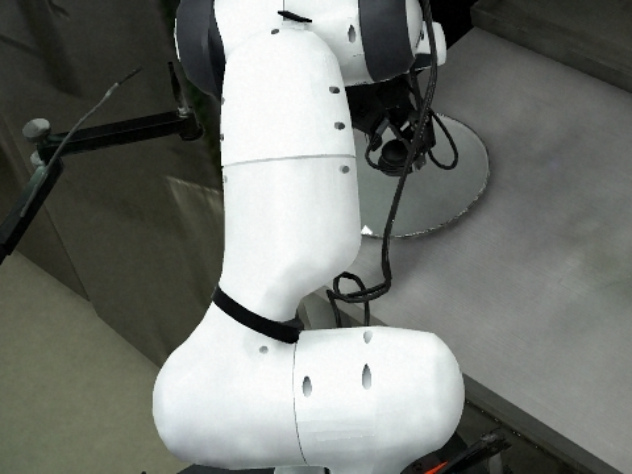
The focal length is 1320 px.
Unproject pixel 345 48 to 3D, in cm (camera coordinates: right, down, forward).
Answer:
(2.5, -16.0, 111.4)

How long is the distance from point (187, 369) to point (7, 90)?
1433 mm

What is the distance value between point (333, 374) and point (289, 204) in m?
0.137

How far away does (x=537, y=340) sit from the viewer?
1.606 meters

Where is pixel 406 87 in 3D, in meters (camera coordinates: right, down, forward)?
(0.114, -0.188, 1.661)

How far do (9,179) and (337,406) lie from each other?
6.221 feet

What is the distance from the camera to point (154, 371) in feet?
9.485

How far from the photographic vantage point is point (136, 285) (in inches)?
99.37

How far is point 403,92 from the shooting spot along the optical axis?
5.526 ft

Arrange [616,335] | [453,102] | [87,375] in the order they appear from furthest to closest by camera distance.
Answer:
[87,375], [453,102], [616,335]

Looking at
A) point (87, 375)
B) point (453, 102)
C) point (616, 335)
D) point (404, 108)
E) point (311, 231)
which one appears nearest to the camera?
point (311, 231)

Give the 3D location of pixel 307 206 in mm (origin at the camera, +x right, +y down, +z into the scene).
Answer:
(-7, -24, 1031)

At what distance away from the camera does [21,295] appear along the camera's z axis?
313.0 centimetres

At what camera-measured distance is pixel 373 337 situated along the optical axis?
104.6 centimetres

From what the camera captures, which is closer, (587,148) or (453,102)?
(587,148)

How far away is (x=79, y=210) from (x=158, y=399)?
1.475 meters

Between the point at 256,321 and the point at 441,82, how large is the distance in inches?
39.46

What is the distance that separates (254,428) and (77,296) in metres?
2.118

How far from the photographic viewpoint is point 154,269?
7.797ft

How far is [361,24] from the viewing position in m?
1.103

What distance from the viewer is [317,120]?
103.8 centimetres

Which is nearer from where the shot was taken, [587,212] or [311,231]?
[311,231]

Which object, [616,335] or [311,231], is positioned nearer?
[311,231]
